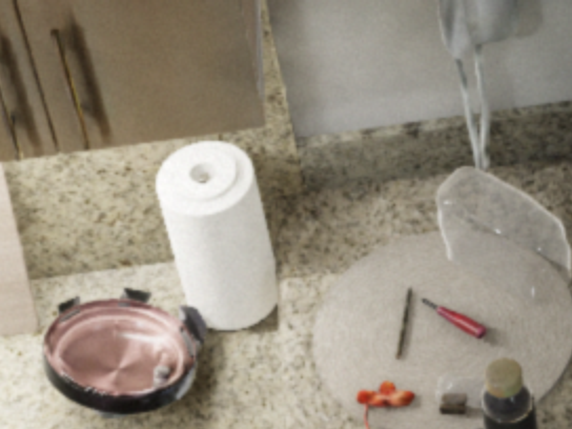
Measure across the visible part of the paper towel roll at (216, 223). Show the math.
Actual size ≈ 29.7 cm
Edges: (196, 143), (242, 327)
Size in the image = √((242 − 196)² + (327 − 143)²) = 190 px
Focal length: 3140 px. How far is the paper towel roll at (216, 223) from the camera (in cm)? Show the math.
Depth = focal length × actual size / size in the image = 3140 × 29.7 / 190 = 490.8 cm
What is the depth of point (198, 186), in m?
4.534
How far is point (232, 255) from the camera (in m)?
4.592
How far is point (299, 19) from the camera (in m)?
4.457
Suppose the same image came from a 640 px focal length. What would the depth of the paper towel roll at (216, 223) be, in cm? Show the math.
Depth = focal length × actual size / size in the image = 640 × 29.7 / 190 = 100.0 cm
